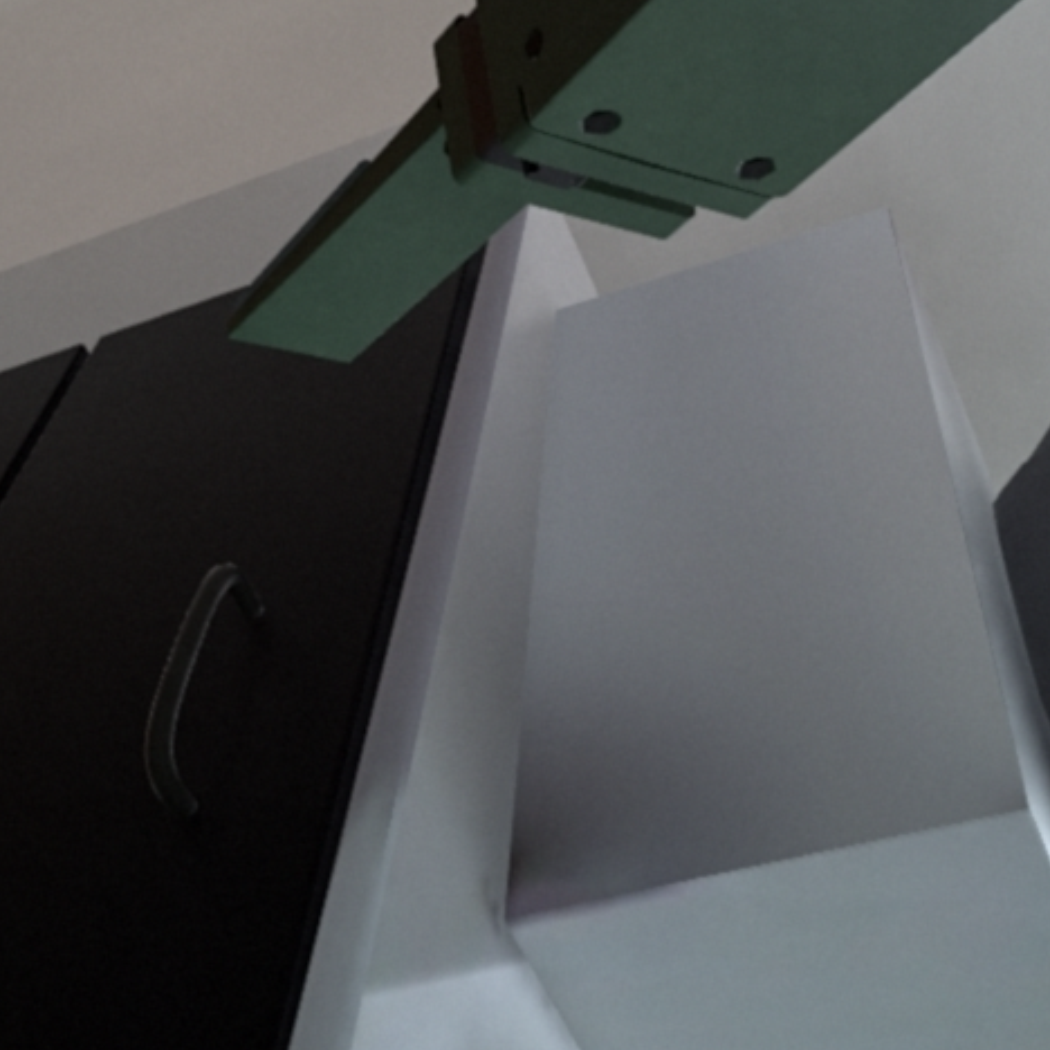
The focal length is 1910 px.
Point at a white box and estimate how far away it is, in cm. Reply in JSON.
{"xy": [835, 754], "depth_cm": 46.8}
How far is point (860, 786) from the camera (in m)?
0.46
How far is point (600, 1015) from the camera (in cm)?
48.2
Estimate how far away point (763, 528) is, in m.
0.56
